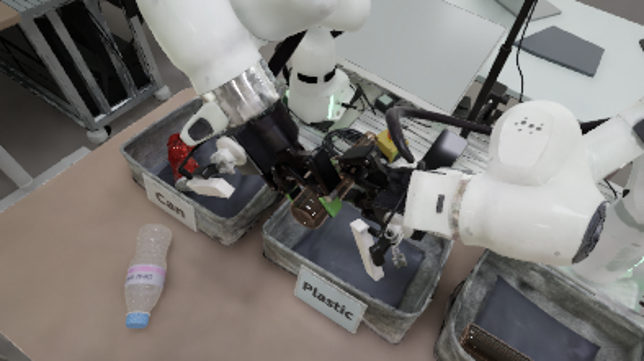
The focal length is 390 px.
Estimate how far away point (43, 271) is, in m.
0.67
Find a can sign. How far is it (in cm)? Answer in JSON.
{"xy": [178, 208], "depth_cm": 71.9}
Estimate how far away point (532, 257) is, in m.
0.41
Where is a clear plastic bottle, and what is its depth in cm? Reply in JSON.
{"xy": [143, 283], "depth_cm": 62.2}
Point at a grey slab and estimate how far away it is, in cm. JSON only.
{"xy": [564, 54], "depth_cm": 134.8}
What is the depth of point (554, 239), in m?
0.38
